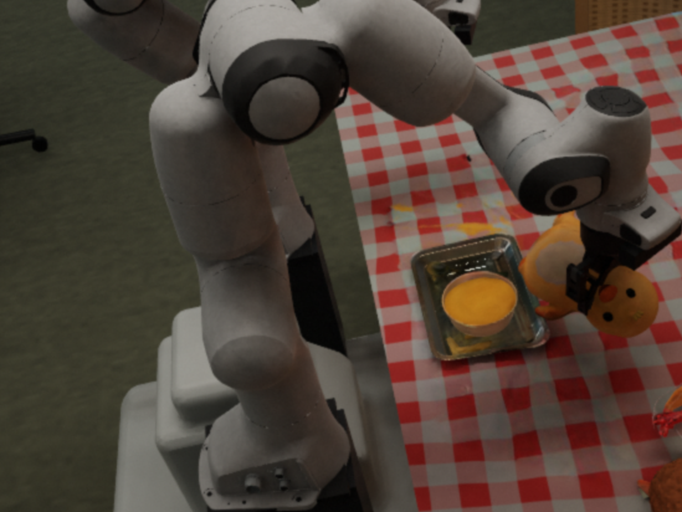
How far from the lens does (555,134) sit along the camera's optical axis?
1086mm

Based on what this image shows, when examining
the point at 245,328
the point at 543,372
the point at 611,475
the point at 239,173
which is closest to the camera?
the point at 239,173

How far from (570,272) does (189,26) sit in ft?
2.147

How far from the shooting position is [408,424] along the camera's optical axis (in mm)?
1369

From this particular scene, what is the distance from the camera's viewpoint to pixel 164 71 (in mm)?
1374

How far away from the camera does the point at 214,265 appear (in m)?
1.108

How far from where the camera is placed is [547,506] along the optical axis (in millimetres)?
1233

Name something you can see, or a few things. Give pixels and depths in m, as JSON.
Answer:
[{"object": "yellow bowl filling", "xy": [495, 313], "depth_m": 1.420}]

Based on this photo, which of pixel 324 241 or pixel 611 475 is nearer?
pixel 611 475

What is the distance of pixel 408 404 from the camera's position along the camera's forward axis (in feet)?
4.578

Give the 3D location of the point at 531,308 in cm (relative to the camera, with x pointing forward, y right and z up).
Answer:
(147.0, 30.1, -8.4)

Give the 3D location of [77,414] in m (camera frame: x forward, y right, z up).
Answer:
(2.466, -0.698, -0.420)

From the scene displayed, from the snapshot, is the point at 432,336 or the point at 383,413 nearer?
the point at 432,336

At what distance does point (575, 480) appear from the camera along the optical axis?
1.253m

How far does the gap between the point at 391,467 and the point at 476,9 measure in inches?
33.07

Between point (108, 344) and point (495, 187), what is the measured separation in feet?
4.489

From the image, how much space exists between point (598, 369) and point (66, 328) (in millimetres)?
1785

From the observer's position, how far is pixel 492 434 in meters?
1.330
